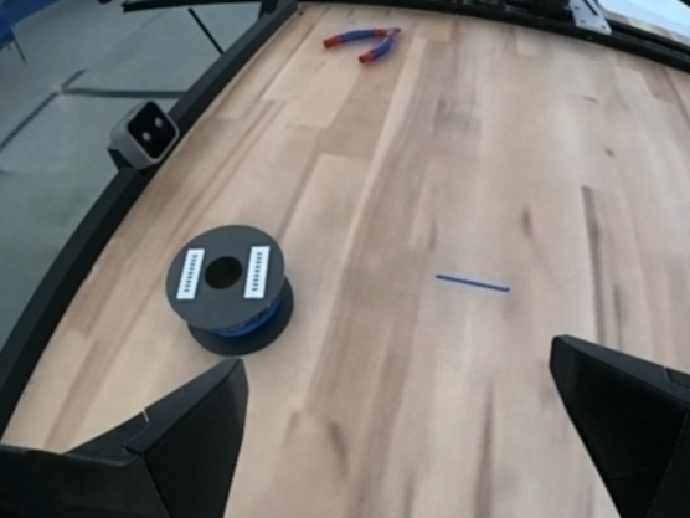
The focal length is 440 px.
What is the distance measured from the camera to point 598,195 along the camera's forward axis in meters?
0.317

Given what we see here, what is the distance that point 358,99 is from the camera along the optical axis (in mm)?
402

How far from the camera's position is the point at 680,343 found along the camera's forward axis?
235 mm

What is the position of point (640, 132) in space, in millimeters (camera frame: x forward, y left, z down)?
(369, -300, -130)

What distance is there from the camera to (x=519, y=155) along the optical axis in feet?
1.137

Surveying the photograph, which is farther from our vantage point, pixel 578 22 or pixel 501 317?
pixel 578 22

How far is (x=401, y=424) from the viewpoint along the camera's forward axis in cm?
22.4

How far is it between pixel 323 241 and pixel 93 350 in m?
0.173

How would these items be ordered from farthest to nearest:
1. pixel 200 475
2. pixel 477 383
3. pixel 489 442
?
pixel 477 383, pixel 489 442, pixel 200 475

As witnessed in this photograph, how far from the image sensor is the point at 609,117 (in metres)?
0.383

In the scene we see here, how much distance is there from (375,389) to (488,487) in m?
0.082

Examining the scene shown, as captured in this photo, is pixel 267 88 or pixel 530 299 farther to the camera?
pixel 267 88

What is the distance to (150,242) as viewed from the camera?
0.309 m

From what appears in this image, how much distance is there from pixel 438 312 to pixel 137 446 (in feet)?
0.727

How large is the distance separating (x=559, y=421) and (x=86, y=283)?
327mm

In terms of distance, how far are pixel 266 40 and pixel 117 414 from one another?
0.446 m

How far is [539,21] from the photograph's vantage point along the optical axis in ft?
1.621

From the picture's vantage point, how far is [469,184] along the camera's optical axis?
1.074 ft

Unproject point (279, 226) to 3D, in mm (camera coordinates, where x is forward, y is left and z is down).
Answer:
(311, 46, -23)

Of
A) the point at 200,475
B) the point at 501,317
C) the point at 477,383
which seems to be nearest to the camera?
the point at 200,475

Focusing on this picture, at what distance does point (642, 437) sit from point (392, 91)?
0.395 m

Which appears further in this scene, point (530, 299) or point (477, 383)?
point (530, 299)

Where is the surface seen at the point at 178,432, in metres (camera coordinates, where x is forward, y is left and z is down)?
(0.070, 0.029, 0.030)
